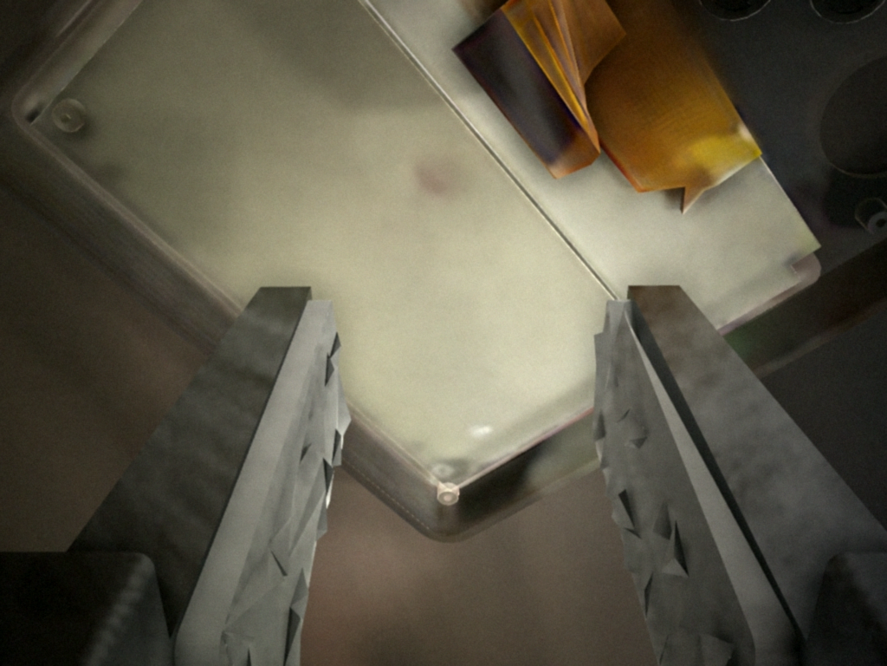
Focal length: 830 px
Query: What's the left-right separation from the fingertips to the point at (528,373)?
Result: right by 0.4 inches
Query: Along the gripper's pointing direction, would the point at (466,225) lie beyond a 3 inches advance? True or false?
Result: false
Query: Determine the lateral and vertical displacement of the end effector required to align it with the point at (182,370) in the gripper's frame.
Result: left by 1.6 inches, down by 0.9 inches
